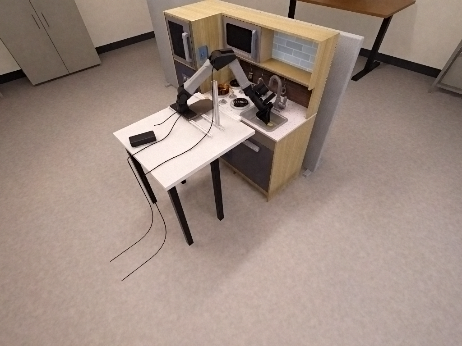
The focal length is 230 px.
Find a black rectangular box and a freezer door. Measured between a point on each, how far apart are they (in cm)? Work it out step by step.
Black rectangular box: pixel (147, 136), depth: about 121.5 cm
Freezer door: pixel (174, 24), depth: about 143.2 cm
Gap across the image: about 72.7 cm
Depth gap = 143.2 - 121.5 = 21.7 cm
Total distance = sqrt(gap across the image^2 + depth gap^2) = sqrt(72.7^2 + 21.7^2) = 75.9 cm
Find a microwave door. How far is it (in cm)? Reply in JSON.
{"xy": [247, 35], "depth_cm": 136.1}
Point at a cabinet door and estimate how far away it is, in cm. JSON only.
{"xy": [250, 151], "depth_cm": 155.5}
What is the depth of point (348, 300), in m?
1.299
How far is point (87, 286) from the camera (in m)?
1.383
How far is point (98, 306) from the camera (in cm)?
131.2
